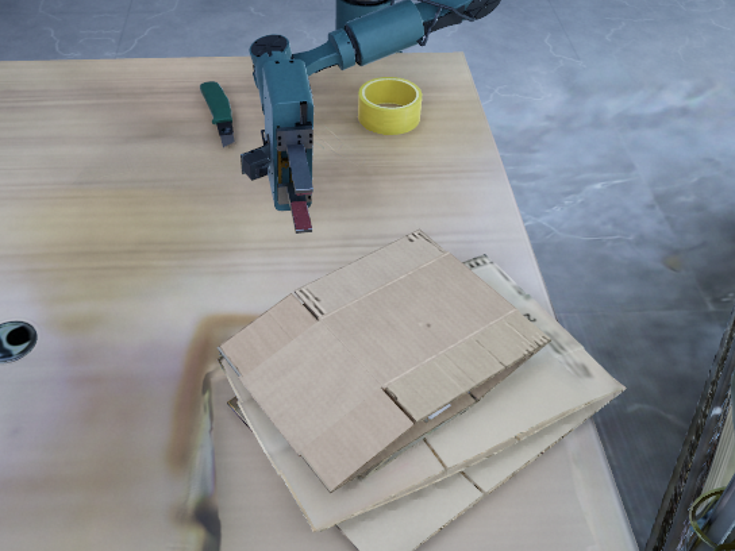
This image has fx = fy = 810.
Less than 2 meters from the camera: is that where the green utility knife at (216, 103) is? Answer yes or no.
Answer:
Yes
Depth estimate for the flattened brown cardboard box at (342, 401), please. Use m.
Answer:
About 0.715 meters.
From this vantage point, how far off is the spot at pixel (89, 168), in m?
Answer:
Close to 1.090 meters.
